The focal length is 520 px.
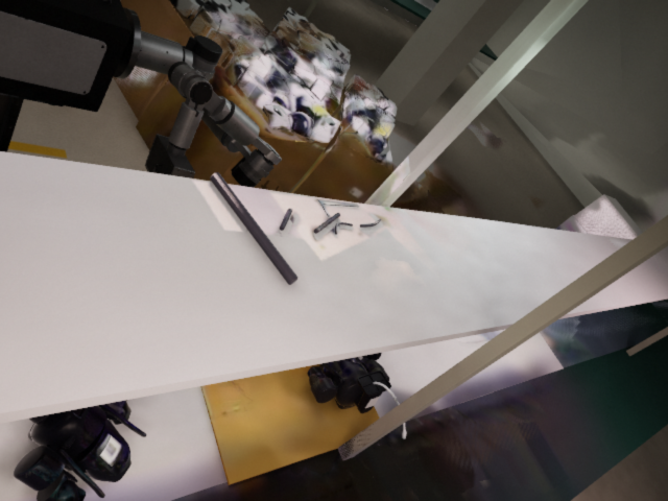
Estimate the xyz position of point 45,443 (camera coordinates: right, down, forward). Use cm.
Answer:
(-46.1, 30.8, 85.2)

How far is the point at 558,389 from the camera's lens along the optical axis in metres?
2.13

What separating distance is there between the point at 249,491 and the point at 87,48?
98.0cm

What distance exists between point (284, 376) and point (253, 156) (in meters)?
0.55

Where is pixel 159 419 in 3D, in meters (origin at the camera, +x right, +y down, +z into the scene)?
(-0.357, 0.344, 1.081)

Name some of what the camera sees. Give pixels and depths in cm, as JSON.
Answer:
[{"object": "upright post", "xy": [424, 156], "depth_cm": 111.7}, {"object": "black multi-headed fixtures", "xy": [337, 378], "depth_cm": 131.7}, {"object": "dark tube", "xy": [231, 199], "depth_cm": 86.0}]

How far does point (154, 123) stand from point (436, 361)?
6.029 feet

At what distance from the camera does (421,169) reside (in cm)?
114.7

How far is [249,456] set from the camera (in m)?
1.14

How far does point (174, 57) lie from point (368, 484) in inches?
44.82

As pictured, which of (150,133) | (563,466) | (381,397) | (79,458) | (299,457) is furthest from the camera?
(150,133)

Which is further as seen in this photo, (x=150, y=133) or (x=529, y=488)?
(x=150, y=133)

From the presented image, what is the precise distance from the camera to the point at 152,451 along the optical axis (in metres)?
1.03

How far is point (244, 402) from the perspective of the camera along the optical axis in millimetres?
1216

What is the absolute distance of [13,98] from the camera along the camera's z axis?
1.42 meters

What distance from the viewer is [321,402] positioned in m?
1.30

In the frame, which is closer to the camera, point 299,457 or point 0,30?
point 0,30

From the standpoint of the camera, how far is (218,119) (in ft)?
3.65
